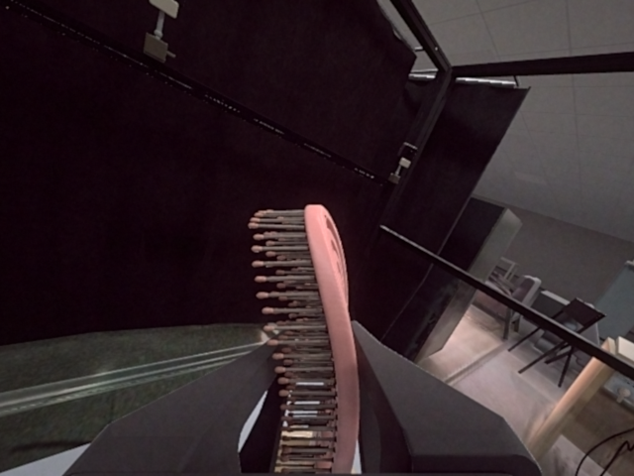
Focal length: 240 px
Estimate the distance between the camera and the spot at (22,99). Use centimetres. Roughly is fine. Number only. 63
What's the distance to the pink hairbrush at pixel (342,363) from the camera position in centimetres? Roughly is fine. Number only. 7
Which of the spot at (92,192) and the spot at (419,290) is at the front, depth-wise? spot at (92,192)
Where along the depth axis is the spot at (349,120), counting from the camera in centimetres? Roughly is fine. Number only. 105
